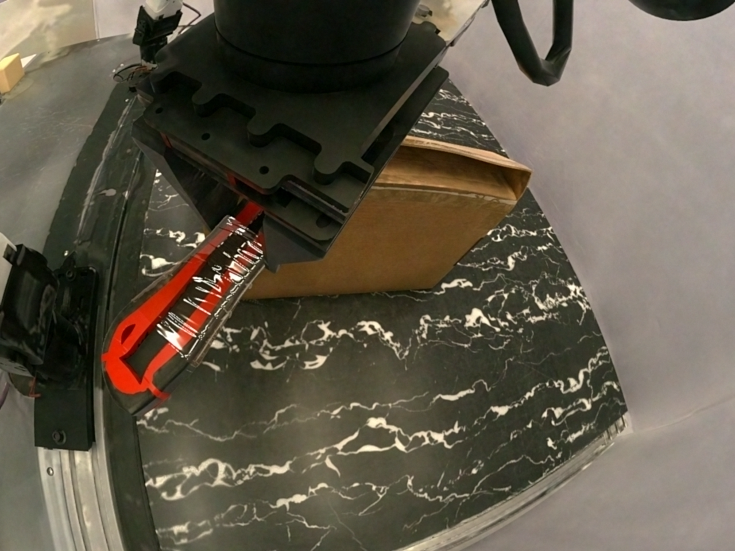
- What is the depth value of the surface at (514, 389)?
- I'd say 15.0 inches.
- How far into the scene is the surface at (136, 414), counting from the camera?
- That's 4.3 inches.
- Please tell me the depth of the surface at (356, 403) as seen from the camera.
- That's 12.5 inches.
